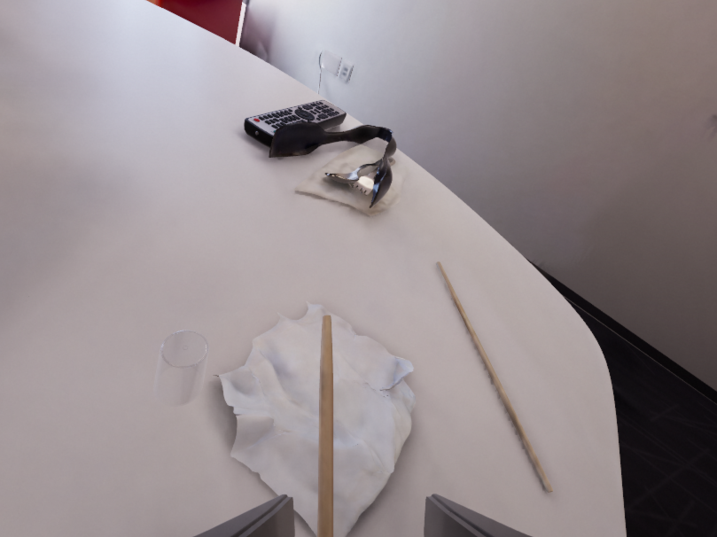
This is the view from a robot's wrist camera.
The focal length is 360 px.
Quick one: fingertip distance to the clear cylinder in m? 0.122
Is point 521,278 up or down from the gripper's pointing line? down
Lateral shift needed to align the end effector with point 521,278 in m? 0.203 to the right
